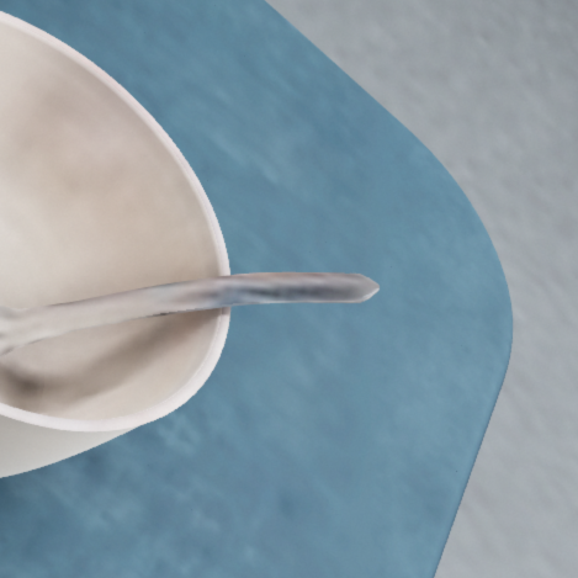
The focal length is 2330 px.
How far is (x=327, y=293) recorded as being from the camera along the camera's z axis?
533 millimetres

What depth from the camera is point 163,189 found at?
559 millimetres

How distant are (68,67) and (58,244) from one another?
0.146 ft

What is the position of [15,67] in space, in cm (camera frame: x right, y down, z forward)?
(-6.5, -5.2, 55.6)

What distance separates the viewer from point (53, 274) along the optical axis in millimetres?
571

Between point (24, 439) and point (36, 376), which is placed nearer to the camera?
point (24, 439)

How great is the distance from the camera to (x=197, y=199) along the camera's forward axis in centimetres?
55.4

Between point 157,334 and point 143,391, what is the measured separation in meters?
0.020

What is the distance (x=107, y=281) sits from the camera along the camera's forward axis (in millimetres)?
565

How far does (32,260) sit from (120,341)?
0.113 feet

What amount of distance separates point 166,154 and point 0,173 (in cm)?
4.3

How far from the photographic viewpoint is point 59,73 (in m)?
0.558

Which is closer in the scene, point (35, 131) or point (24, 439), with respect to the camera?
point (24, 439)

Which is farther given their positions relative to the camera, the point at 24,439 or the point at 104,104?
the point at 104,104

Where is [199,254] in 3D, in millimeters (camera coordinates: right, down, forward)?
(-21, -8, 550)

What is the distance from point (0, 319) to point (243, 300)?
0.059m

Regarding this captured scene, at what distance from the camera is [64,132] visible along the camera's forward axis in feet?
1.852

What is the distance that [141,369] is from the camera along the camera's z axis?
1.781 ft

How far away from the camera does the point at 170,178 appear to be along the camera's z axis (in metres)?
0.558

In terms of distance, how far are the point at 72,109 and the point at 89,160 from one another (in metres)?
0.013

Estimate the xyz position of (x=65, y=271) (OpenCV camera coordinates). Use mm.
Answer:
(-54, -4, 570)
